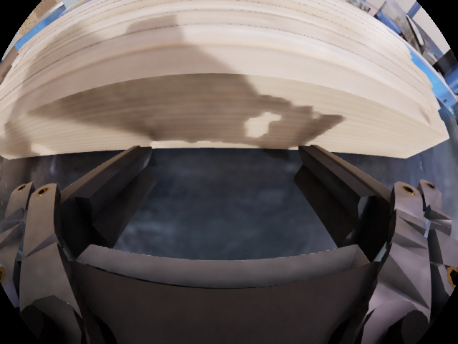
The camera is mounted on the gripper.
(1) how much to nudge the hand left or right for point column 384, row 155
Round it. Tell me briefly.
Solution: For point column 384, row 155: 15 cm right.
(2) L/R offset to point column 415, row 175 from the tips? Round it. Tell me briefly.
Solution: 23 cm right, more or less.
(3) In the camera's picture, would you move the gripper up or down to point at point column 415, row 175? Tell me briefly.
Solution: Direction: down.
(4) Measure the gap from the fingertips to point column 249, row 159. Round it. Tell me briefly.
Solution: 2 cm in a straight line.
